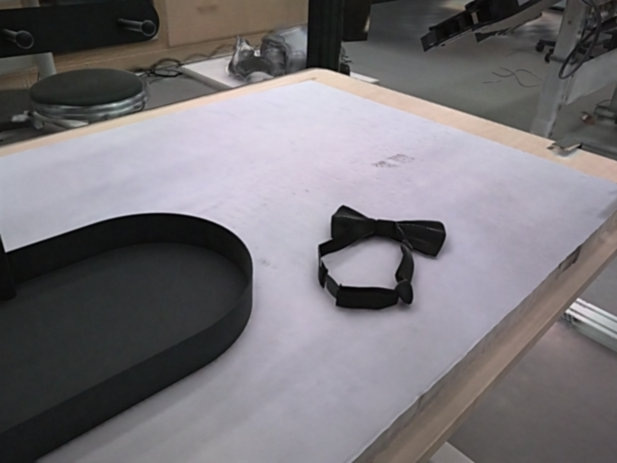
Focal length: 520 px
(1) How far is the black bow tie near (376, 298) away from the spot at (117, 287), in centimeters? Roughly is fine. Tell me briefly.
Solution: Around 19 centimetres.
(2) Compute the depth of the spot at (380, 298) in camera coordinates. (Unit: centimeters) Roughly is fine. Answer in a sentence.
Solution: It's 38 centimetres away.
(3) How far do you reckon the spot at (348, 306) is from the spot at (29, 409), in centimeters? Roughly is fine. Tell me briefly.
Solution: Estimated: 21 centimetres.
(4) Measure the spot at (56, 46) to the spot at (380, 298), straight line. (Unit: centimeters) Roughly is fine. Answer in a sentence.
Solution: That's roughly 26 centimetres.
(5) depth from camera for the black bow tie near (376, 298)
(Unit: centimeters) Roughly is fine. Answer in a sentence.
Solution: It's 38 centimetres away.
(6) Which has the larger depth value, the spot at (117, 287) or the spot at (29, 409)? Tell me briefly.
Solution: Looks like the spot at (117, 287).
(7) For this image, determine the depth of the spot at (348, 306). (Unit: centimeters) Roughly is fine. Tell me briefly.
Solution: Approximately 38 centimetres.
